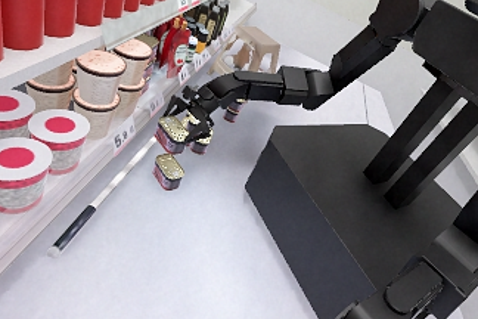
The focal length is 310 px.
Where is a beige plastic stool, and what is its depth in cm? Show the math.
Pixel: (222, 62)
Opposite edges: (221, 51), (280, 48)
Apparent size = √((280 − 221)² + (51 − 48)²) = 59 px
True size ≈ 28.0 cm
Depth = focal length × true size ÷ apparent size = 310 × 28.0 ÷ 59 = 147.1 cm
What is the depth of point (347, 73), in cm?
87.8
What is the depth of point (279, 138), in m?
0.92
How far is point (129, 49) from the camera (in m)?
0.79
